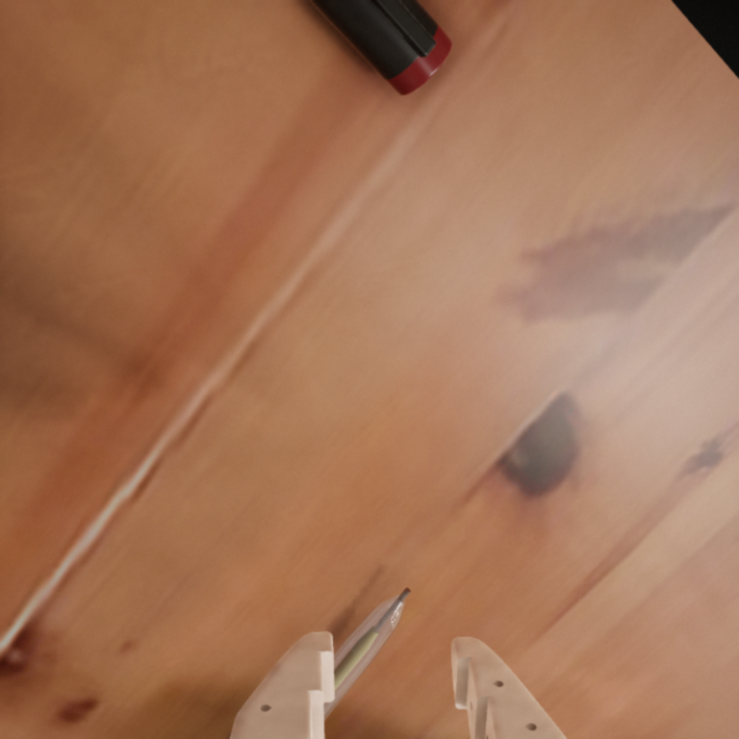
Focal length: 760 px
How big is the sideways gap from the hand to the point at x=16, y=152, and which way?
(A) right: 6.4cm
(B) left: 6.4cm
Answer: B
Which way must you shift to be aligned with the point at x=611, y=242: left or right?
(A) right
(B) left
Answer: A
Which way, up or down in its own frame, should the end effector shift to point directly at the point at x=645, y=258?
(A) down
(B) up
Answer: B
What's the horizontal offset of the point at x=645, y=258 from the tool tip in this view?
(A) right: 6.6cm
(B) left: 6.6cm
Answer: A
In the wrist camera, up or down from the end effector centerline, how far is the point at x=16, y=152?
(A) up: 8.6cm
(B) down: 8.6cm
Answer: A
